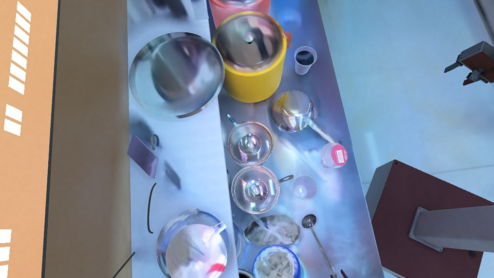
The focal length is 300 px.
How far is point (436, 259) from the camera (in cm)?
155.7
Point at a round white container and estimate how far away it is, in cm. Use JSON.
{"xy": [202, 257], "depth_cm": 75.4}
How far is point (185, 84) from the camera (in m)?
1.02
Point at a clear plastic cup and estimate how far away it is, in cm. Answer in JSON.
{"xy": [338, 153], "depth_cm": 111.7}
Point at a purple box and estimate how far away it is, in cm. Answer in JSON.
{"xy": [140, 153], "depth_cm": 91.5}
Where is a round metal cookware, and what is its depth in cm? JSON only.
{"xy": [194, 83], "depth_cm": 102.1}
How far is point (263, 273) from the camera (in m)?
1.08
